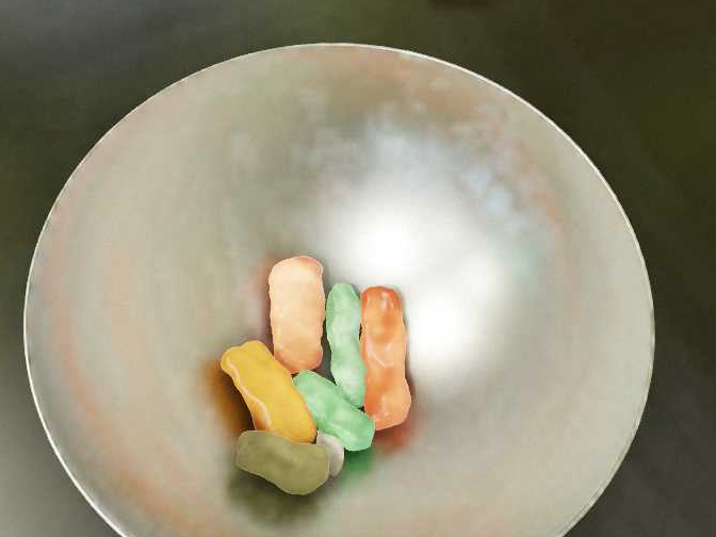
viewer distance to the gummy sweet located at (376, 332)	194 mm.
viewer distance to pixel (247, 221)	197 mm.
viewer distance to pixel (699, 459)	193 mm.
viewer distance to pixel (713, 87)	250 mm.
